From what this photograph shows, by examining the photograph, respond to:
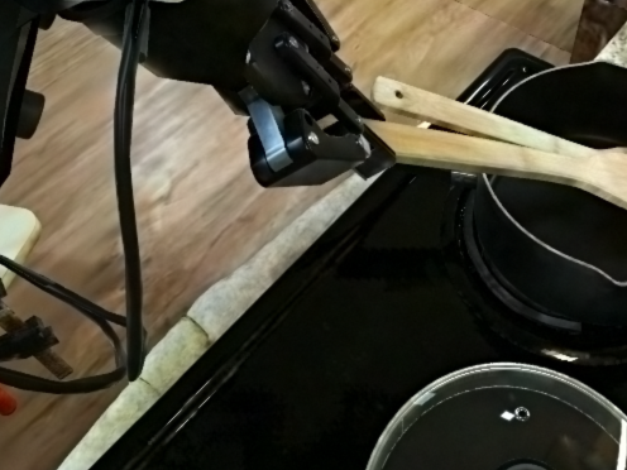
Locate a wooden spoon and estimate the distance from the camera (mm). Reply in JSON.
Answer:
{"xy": [597, 176], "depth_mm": 407}

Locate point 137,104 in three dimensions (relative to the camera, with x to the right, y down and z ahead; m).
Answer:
(-0.505, -0.387, 2.011)

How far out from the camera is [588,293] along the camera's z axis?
1.553 feet

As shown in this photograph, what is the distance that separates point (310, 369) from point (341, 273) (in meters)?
0.09

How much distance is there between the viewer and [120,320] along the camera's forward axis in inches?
13.56

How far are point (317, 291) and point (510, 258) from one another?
0.543ft

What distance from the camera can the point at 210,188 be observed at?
1.81 m

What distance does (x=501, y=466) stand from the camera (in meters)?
0.42

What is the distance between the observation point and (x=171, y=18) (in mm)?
235

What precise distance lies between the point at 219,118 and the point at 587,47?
1.02 metres

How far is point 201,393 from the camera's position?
547mm

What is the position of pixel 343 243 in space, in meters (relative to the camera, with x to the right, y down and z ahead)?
(0.028, 0.005, 0.600)

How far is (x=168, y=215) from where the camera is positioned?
178.2 centimetres

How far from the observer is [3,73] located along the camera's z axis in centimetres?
24.0
